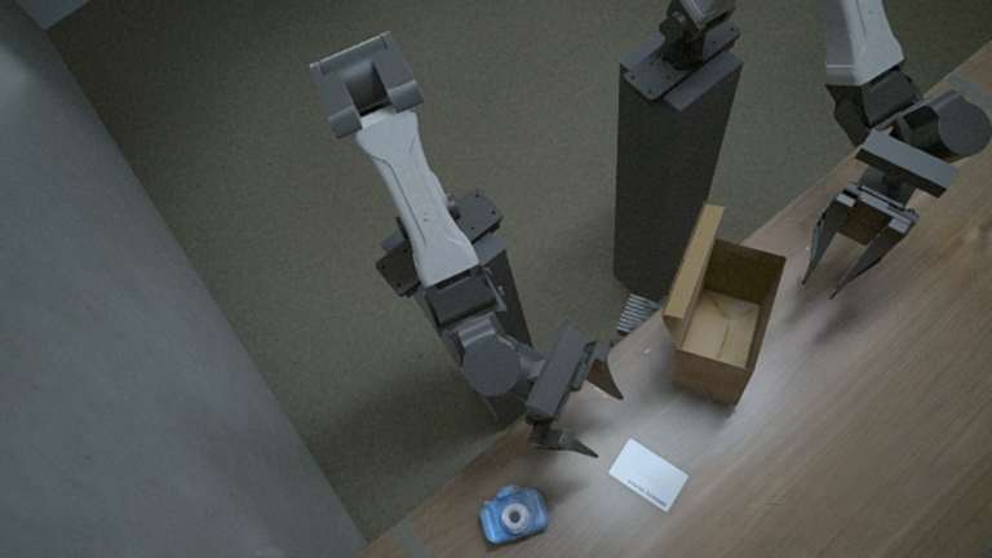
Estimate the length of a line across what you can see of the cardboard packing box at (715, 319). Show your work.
True size ~ 19.9 cm
Opposite edges: (691, 391), (740, 245)
Size in the image = sqrt((740 - 691)**2 + (391 - 245)**2) = 154 px
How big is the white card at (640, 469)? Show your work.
True size ~ 8.6 cm
Opposite edges: (618, 454), (677, 494)
Size in the image = sqrt((677 - 618)**2 + (494 - 454)**2) = 71 px
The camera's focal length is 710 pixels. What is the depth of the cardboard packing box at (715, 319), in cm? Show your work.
Depth = focal length * true size / size in the image = 710 * 19.9 / 154 = 91.7 cm
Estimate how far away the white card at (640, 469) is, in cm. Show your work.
Depth = focal length * true size / size in the image = 710 * 8.6 / 71 = 86.0 cm
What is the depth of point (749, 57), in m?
2.197
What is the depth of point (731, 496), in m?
0.884
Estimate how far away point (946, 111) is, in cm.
72.7
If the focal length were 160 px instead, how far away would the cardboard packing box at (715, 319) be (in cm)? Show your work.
Depth = focal length * true size / size in the image = 160 * 19.9 / 154 = 20.7 cm
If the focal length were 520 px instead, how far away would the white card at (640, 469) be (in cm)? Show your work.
Depth = focal length * true size / size in the image = 520 * 8.6 / 71 = 63.0 cm
